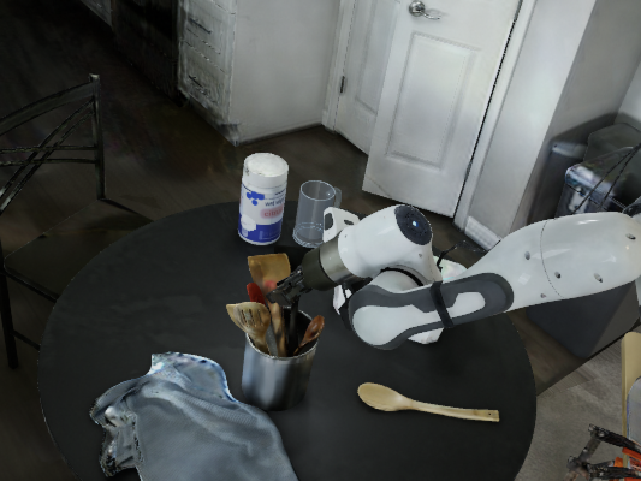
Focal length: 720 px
**Say the depth of the black chair at (29, 265).**
Relative to the camera, the black chair at (29, 265) sits at a depth of 2.09 metres.

**So which is further, the white lidded canister at (262, 225) or the wooden spoon at (378, 397)?**
Comparing how far the white lidded canister at (262, 225) and the wooden spoon at (378, 397) are from the camera, the farther is the white lidded canister.

**Camera-wise, the spot at pixel (544, 61) or the wooden utensil at (256, 332), which is closer?**
Between the wooden utensil at (256, 332) and the spot at pixel (544, 61), the nearer to the camera turns out to be the wooden utensil at (256, 332).

**Please report the distance between the lens and the spot at pixel (302, 441).**
The spot at pixel (302, 441) lies at roughly 1.38 metres from the camera.

